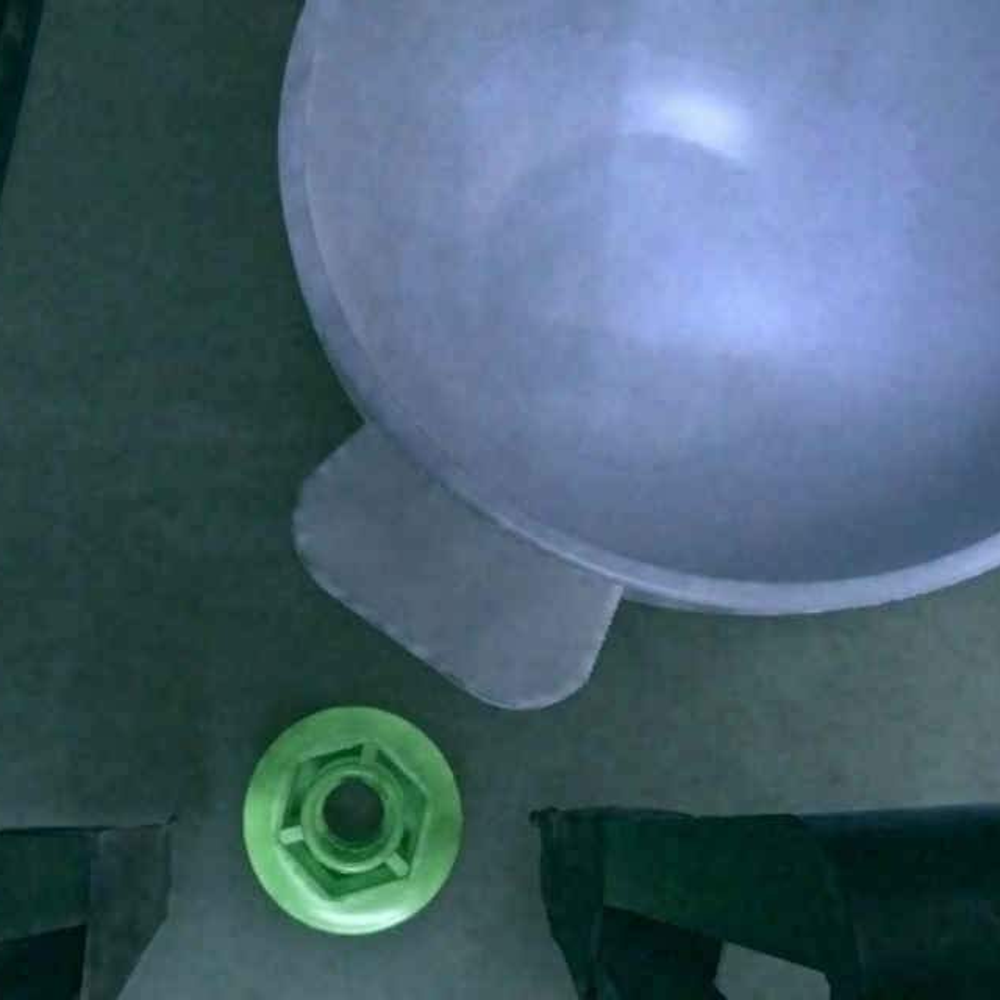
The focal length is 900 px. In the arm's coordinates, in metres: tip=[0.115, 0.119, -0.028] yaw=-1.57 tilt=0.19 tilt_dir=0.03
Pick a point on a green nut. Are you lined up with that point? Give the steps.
Green nut: at (394, 866)
Where the gripper would land: (356, 817)
Error right in the picture ≈ 0.006 m
Error up in the picture ≈ -0.005 m
Picture right, in the arm's axes = (cos(yaw), sin(yaw)) = (cos(-1.57), sin(-1.57)) = (0.001, -1.000)
Picture up, in the arm's axes = (-sin(yaw), cos(yaw)) = (1.000, 0.001)
Move = error right · picture right + error up · picture up = 0.006 · (0.001, -1.000) + (-0.005) · (1.000, 0.001) = (-0.005, -0.006) m
Goal = tip + move = (0.115, 0.119) + (-0.005, -0.006) = (0.110, 0.113) m
Distance to move = √((-0.005)² + (-0.006)²) = 0.008 m
Lined up (within 0.02 m)? 0.008 < 0.02, so yes
